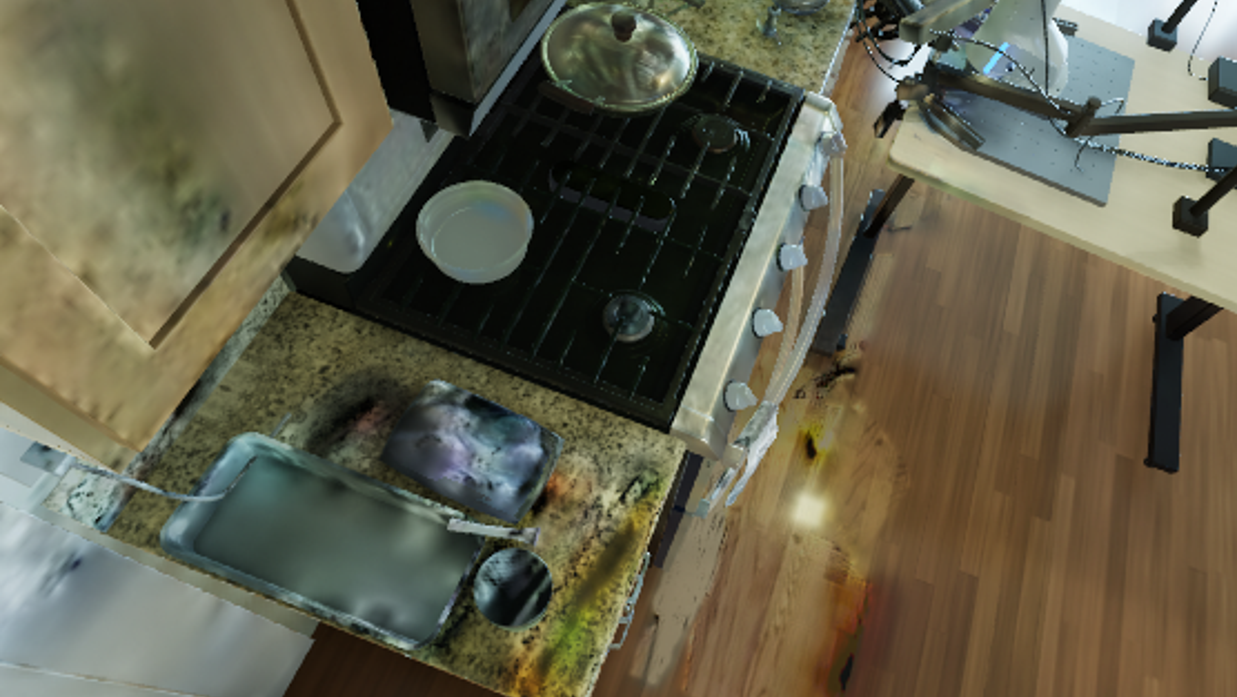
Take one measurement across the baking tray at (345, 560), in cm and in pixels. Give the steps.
Physical size ≈ 17.6 cm
Edge pixels: (321, 616), (369, 476)
Size in pixels = √((369 - 321)² + (616 - 476)²) = 148 px
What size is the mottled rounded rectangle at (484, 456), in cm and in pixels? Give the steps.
Physical size ≈ 22.1 cm
Edge pixels: (402, 415), (544, 486)
Size in pixels = √((544 - 402)² + (486 - 415)²) = 159 px
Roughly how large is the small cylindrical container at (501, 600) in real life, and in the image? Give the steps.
Physical size ≈ 9.7 cm
Edge pixels: (512, 548), (512, 632)
Size in pixels = 632 - 548 = 84 px
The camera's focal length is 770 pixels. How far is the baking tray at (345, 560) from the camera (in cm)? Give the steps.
Distance = focal length × physical size / size in pixels = 770 × 17.6 / 148 = 91.6 cm
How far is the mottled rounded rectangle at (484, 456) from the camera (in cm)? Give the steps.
Distance = focal length × physical size / size in pixels = 770 × 22.1 / 159 = 107.0 cm
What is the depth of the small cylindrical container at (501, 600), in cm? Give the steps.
Distance = focal length × physical size / size in pixels = 770 × 9.7 / 84 = 88.9 cm
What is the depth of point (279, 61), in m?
0.54
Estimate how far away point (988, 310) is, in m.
2.47
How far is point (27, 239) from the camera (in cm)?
39.8
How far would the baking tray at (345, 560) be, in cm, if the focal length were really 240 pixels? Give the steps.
Distance = focal length × physical size / size in pixels = 240 × 17.6 / 148 = 28.5 cm
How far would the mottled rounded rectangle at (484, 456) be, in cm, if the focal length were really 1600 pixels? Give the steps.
Distance = focal length × physical size / size in pixels = 1600 × 22.1 / 159 = 222.4 cm
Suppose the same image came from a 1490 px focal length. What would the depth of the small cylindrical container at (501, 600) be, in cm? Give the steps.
Distance = focal length × physical size / size in pixels = 1490 × 9.7 / 84 = 172.1 cm
